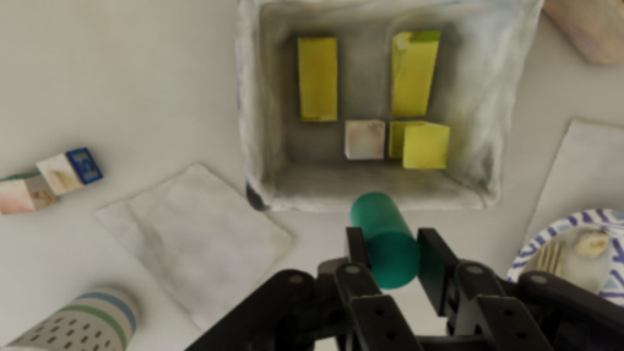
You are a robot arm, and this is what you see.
narrower than 1 cm, the yellow block at (325,53)?
Answer: no
Give an estimate of the distance between the white napkin at (215,254) and the yellow block at (325,53).
Answer: ~20.4 cm
Please identify which of the yellow block at (325,53) and the white napkin at (215,254) is nearest the camera.
Answer: the yellow block
